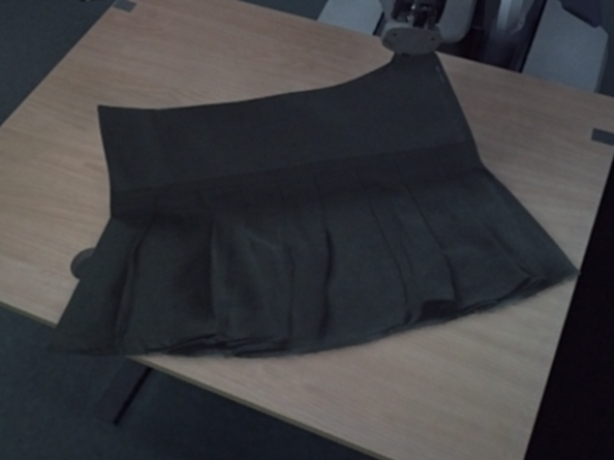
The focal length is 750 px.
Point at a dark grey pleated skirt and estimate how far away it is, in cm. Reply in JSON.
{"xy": [205, 234], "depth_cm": 92.5}
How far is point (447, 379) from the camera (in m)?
0.813
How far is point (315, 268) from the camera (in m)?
0.892
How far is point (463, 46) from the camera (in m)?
1.559
